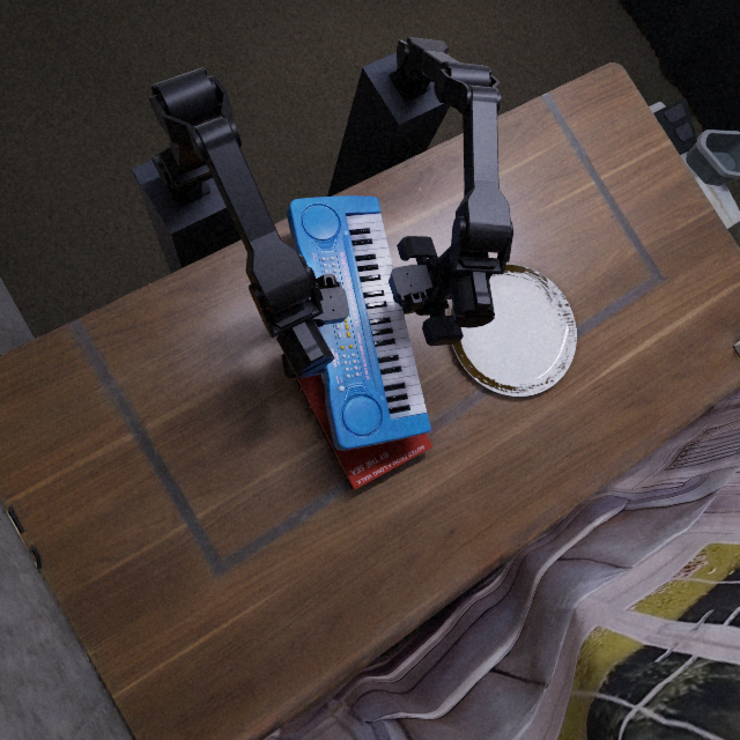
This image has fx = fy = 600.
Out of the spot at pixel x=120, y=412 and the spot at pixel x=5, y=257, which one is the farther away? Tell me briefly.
Looks like the spot at pixel x=5, y=257.
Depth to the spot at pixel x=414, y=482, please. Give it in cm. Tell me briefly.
106.7 centimeters.
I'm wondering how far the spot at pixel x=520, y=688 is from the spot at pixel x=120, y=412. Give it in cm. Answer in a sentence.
It's about 72.9 centimeters.
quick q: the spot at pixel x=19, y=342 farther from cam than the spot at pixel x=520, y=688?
yes
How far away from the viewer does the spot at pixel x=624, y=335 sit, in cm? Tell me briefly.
Approximately 120.5 centimeters.
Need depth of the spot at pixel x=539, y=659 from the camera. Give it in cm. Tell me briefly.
Approximately 72.9 centimeters.
